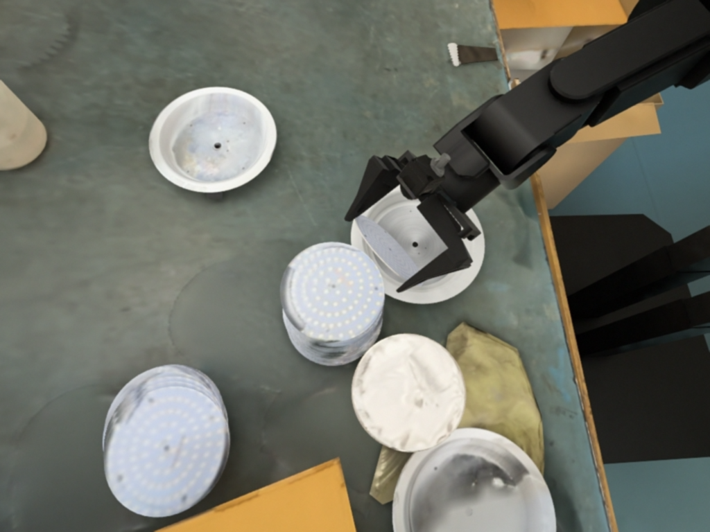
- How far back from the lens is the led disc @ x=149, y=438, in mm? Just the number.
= 396
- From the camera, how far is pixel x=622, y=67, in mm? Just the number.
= 370
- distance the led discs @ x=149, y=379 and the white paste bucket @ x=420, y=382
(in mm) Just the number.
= 267
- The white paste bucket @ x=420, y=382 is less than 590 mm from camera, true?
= Yes.
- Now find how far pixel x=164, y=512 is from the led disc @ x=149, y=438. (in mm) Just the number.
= 65
